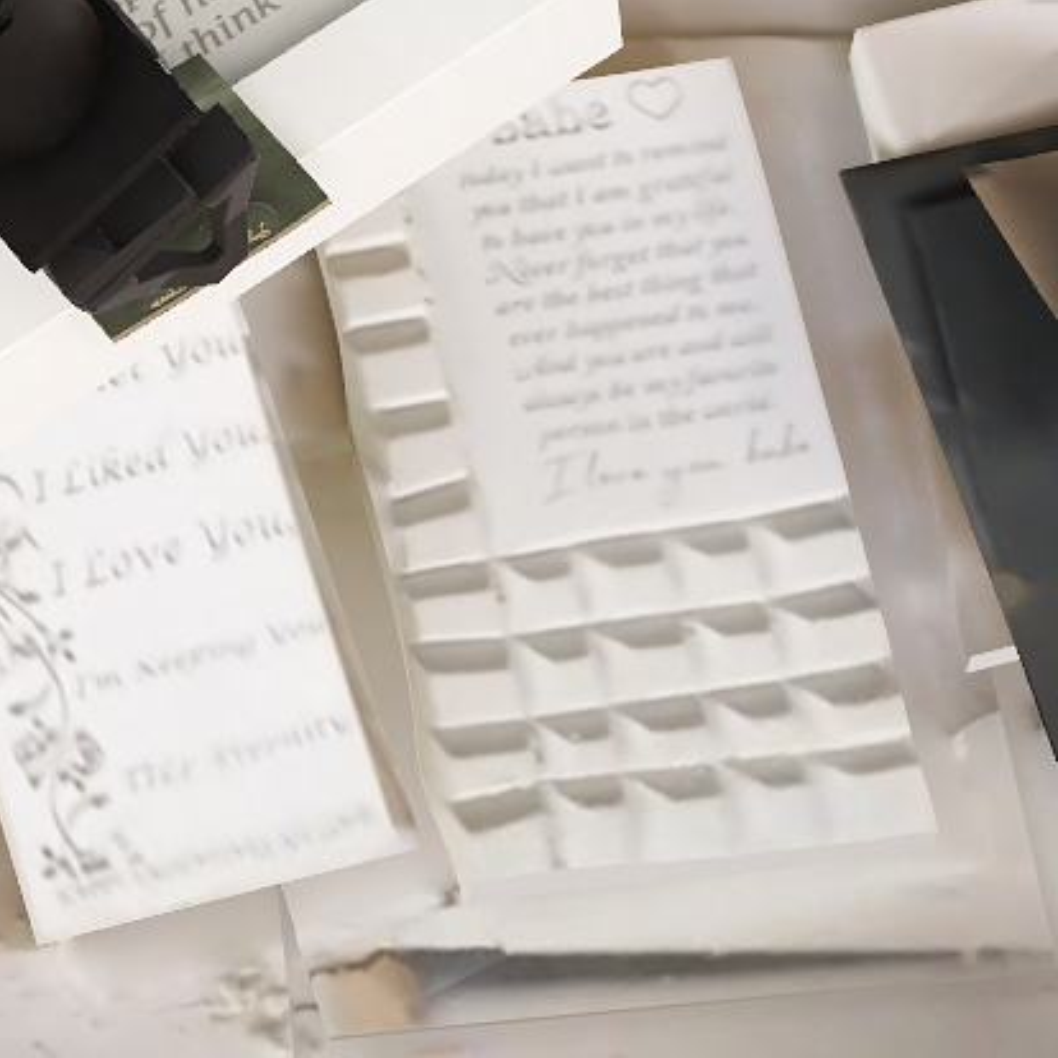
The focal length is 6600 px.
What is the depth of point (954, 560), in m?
2.064
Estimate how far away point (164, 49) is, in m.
1.975
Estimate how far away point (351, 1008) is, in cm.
199.7
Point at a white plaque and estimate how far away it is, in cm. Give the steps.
Pixel: (709, 650)
Opposite edges: (380, 563), (835, 444)
Size in the image = √((835 − 380)² + (563 − 444)²) = 470 px
Actual size ≈ 15.0 cm
Distance from the camera = focal length × actual size / size in the image = 6600 × 15.0 / 470 = 210.6 cm
